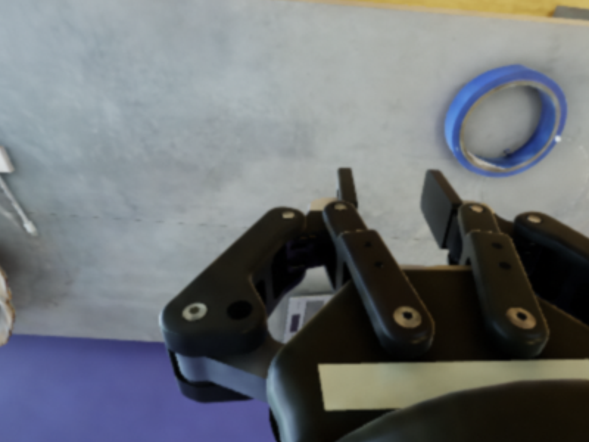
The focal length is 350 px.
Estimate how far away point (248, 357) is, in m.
0.08
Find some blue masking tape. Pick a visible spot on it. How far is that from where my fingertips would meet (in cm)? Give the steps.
Where the fingertips would meet: pixel (387, 185), depth ≈ 17.2 cm
Blue masking tape: pixel (508, 78), depth ≈ 27.5 cm
Ahead = object depth - fingertip depth = 27.5 - 17.2 = 10.3 cm
Right of the fingertips ≈ 11.0 cm
Down from the fingertips ≈ -9.2 cm
Straight-line distance = √(ahead² + right² + down²) = √(10.3² + 11.0² + (-9.2)²) = 17.7 cm
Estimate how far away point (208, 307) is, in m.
0.08
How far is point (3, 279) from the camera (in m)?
0.37
